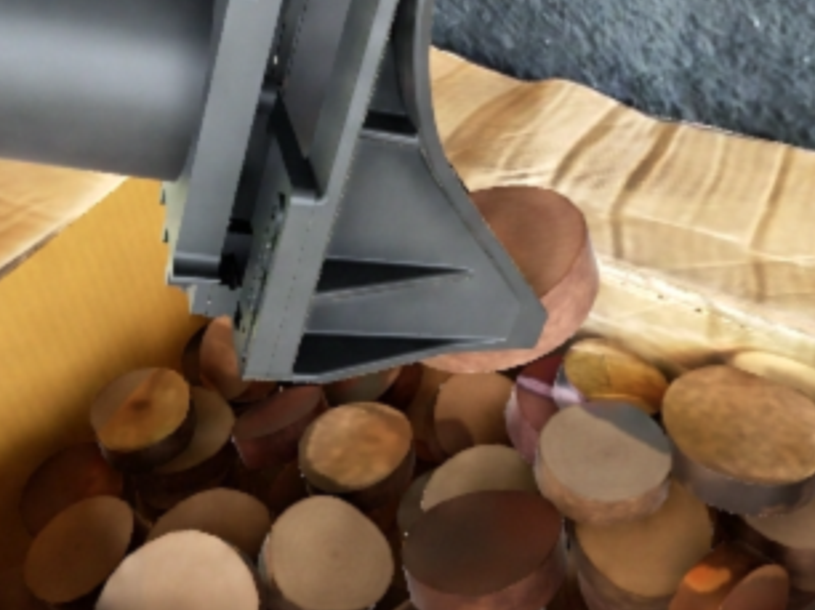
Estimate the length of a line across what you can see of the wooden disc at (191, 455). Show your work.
Physical size ≈ 5.5 cm
Endpoints: (168, 493), (226, 402)
Size in pixels = √((226 - 168)² + (493 - 402)²) = 108 px
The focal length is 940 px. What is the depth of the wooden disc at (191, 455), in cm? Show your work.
Distance from the camera = focal length × physical size / size in pixels = 940 × 5.5 / 108 = 47.9 cm
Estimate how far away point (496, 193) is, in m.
0.306
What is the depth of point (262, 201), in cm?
22.7
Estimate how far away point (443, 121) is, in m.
0.538
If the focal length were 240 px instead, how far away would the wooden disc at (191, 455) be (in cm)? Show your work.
Distance from the camera = focal length × physical size / size in pixels = 240 × 5.5 / 108 = 12.2 cm
